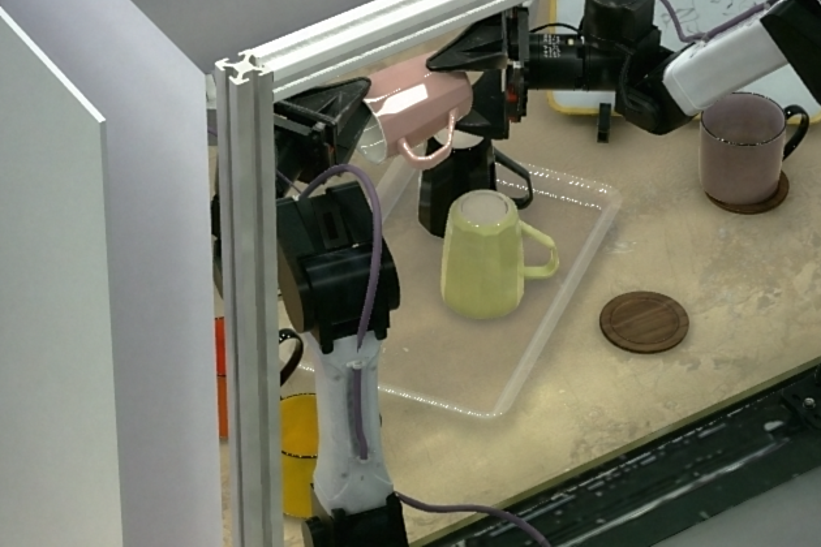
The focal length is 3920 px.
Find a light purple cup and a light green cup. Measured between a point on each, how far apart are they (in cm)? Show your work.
Light purple cup: pixel (746, 171), depth ≈ 407.3 cm
Light green cup: pixel (468, 265), depth ≈ 392.8 cm
Difference across the image ≈ 30.2 cm
Depth difference = 407.3 - 392.8 = 14.5 cm
Distance = √(difference across the image² + depth difference²) = √(30.2² + 14.5²) = 33.5 cm
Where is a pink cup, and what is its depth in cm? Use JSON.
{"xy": [403, 87], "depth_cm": 381.7}
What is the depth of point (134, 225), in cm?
293.4
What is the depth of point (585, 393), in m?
3.89
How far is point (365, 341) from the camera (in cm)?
344.2
